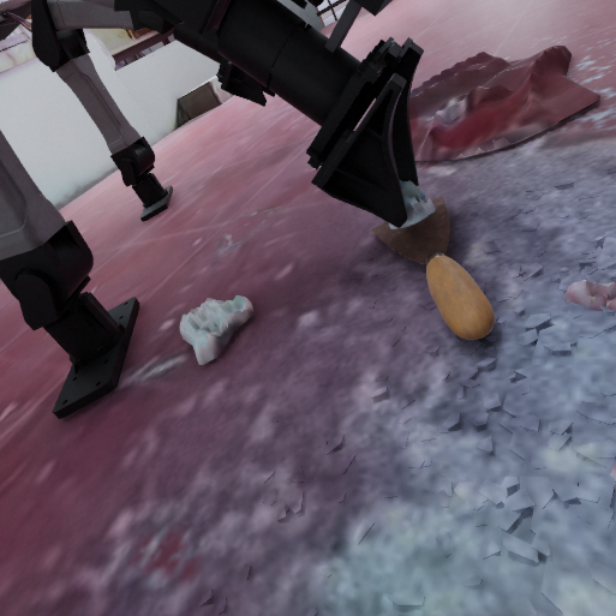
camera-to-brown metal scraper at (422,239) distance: 16.0 in
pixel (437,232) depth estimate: 15.9 in
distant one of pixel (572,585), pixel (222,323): pixel (222,323)
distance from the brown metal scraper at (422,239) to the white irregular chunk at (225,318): 7.6 in
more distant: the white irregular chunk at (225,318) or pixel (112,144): pixel (112,144)
